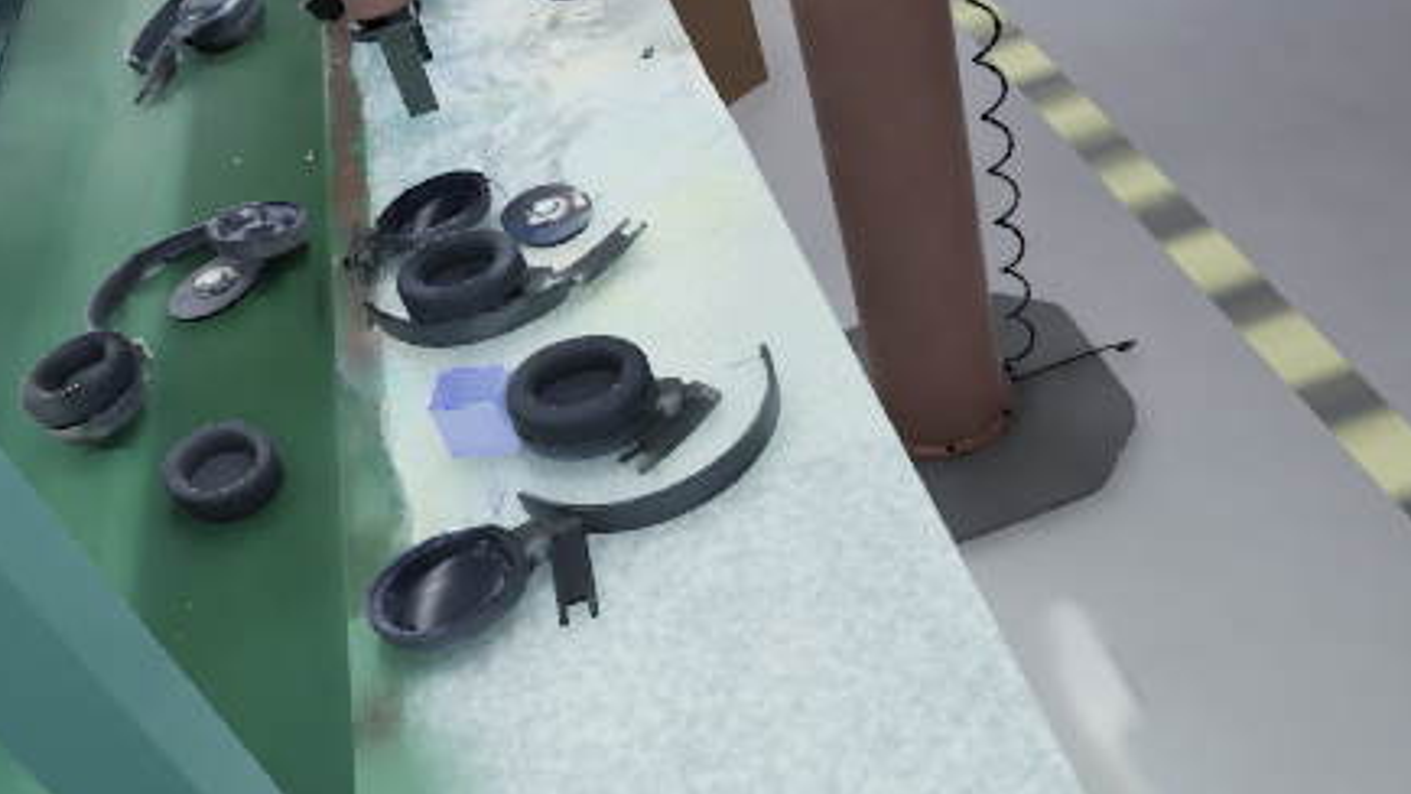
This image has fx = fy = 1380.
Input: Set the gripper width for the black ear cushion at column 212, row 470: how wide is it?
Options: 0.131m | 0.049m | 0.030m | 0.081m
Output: 0.081m
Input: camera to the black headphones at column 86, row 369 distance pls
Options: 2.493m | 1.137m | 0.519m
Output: 1.137m
